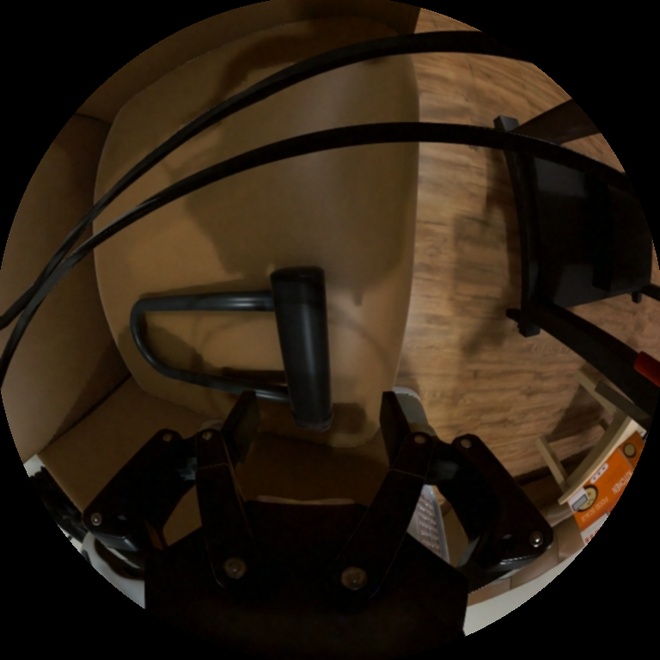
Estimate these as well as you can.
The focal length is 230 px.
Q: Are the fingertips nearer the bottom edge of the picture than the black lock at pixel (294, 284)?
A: Yes
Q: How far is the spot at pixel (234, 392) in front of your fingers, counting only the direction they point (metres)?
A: 0.087 metres
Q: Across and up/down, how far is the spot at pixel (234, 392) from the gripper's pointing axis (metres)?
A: 0.096 metres left and 0.051 metres down
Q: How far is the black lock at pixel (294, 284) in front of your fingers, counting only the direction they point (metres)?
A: 0.041 metres
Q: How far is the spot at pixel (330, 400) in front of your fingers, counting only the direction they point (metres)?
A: 0.070 metres
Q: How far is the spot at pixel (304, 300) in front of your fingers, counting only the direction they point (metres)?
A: 0.042 metres
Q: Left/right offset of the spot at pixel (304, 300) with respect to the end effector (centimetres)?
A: 1.0 centimetres left
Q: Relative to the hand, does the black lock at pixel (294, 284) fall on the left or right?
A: Left
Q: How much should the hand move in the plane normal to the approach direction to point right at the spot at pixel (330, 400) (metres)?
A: 0.008 metres right and 0.046 metres down
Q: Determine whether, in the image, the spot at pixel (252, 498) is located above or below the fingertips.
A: Below
